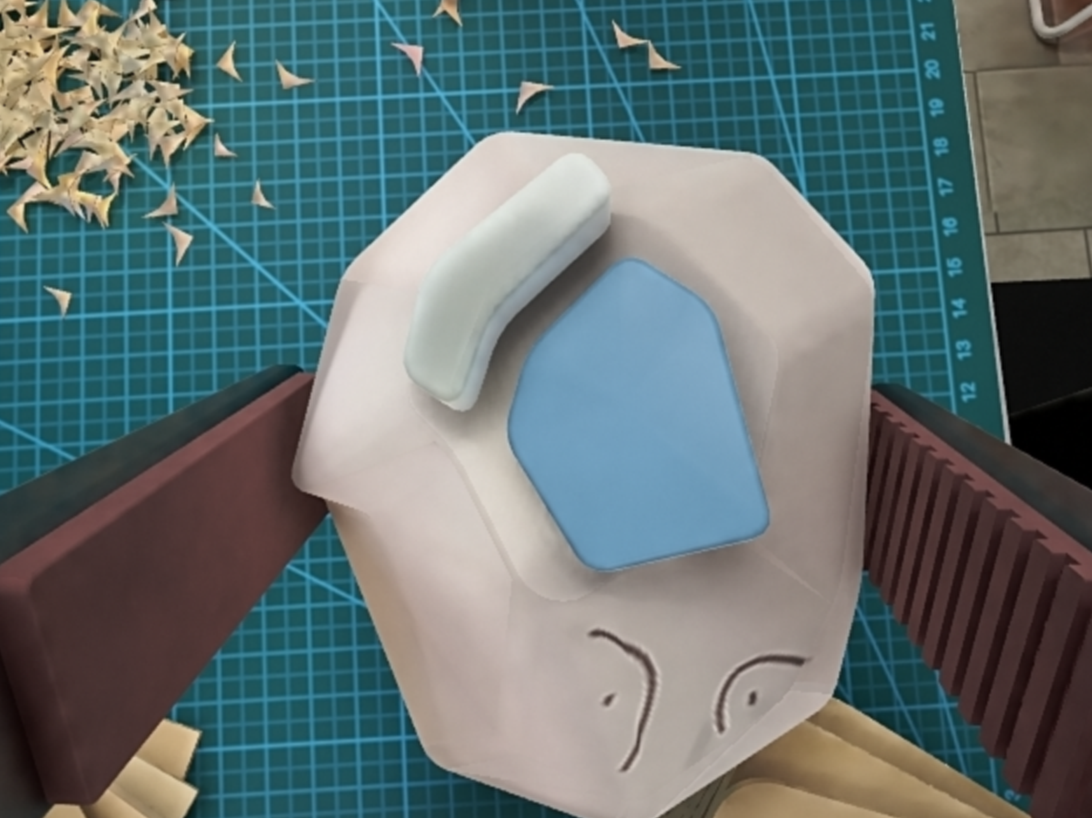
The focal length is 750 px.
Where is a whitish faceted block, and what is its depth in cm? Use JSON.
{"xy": [688, 482], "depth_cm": 6.7}
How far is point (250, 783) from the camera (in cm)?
16.5
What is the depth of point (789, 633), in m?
0.086
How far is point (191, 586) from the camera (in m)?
0.068
